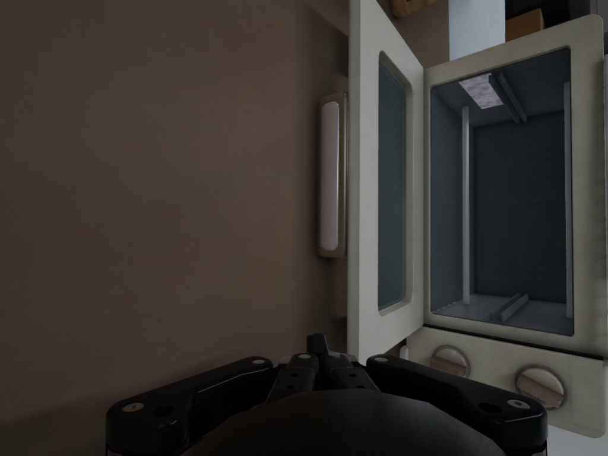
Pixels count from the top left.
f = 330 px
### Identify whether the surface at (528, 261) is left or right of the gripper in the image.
Looks like right.

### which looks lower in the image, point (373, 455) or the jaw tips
Point (373, 455) is lower in the image.

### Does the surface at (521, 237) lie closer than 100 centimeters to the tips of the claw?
Yes.

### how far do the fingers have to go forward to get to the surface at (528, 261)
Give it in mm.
299 millimeters.

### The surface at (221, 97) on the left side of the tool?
Yes.

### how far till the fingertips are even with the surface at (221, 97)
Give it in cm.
2.3 centimeters in the pointing direction.

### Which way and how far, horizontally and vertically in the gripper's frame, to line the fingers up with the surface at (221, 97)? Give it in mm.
It's 59 millimeters left and 154 millimeters up in the gripper's frame.

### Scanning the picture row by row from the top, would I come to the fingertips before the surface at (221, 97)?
No.

